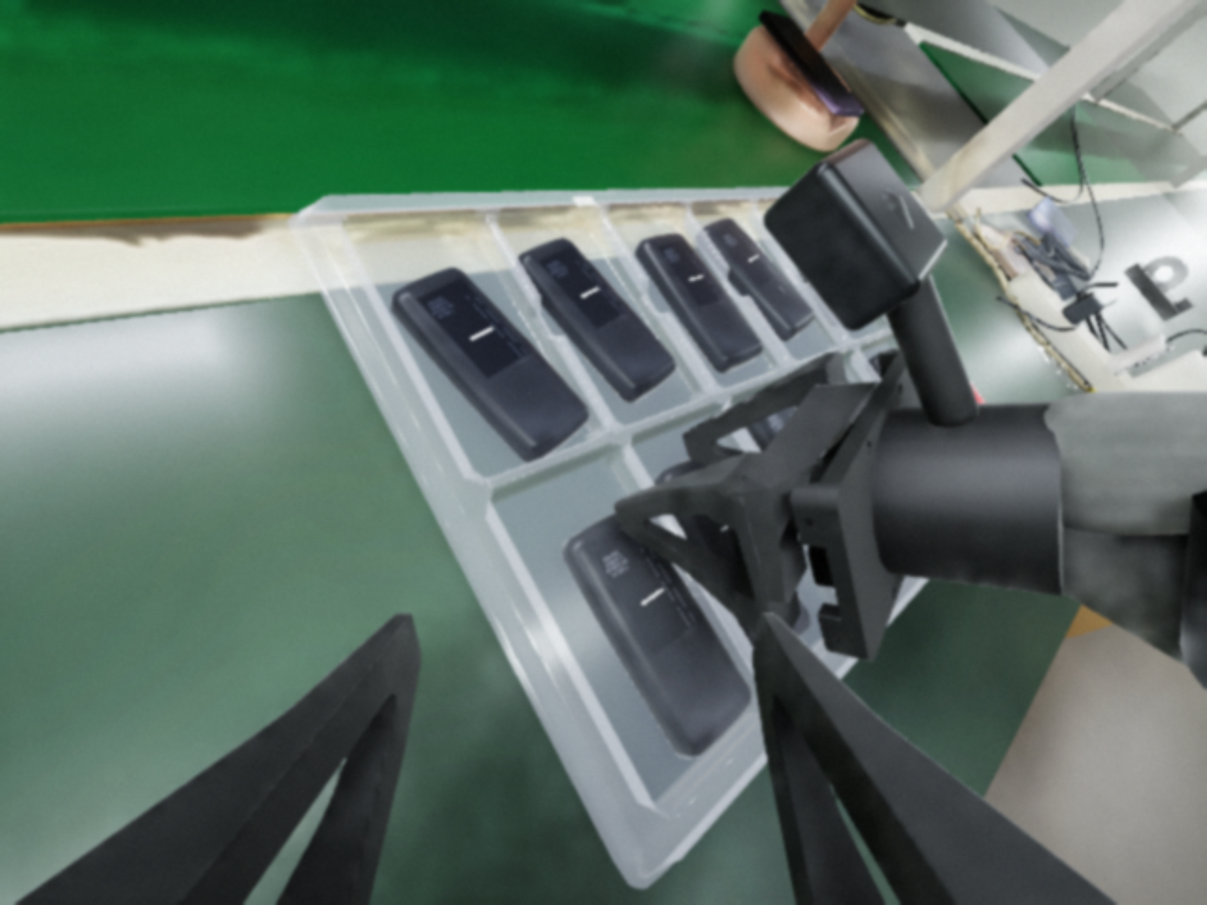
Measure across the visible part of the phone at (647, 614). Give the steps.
Real size: about 10.8 cm
Endpoints: (591, 524), (722, 735)
Size in pixels = sqrt((722 - 591)^2 + (735 - 524)^2) = 248 px
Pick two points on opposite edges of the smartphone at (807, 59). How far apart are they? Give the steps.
Real size: about 15.2 cm
Endpoints: (768, 11), (852, 116)
Size in pixels = sqrt((852 - 768)^2 + (116 - 11)^2) = 134 px
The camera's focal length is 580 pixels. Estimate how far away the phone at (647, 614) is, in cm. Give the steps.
Distance from the camera = focal length * real size / size in pixels = 580 * 10.8 / 248 = 25.3 cm
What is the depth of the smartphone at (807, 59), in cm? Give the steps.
Distance from the camera = focal length * real size / size in pixels = 580 * 15.2 / 134 = 65.8 cm
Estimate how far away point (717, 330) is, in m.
0.385
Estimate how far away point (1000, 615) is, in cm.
41.8
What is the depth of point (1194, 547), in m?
0.127
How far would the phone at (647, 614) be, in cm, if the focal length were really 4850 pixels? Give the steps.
Distance from the camera = focal length * real size / size in pixels = 4850 * 10.8 / 248 = 211.2 cm
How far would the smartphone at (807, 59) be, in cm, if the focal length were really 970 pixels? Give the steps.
Distance from the camera = focal length * real size / size in pixels = 970 * 15.2 / 134 = 110.0 cm
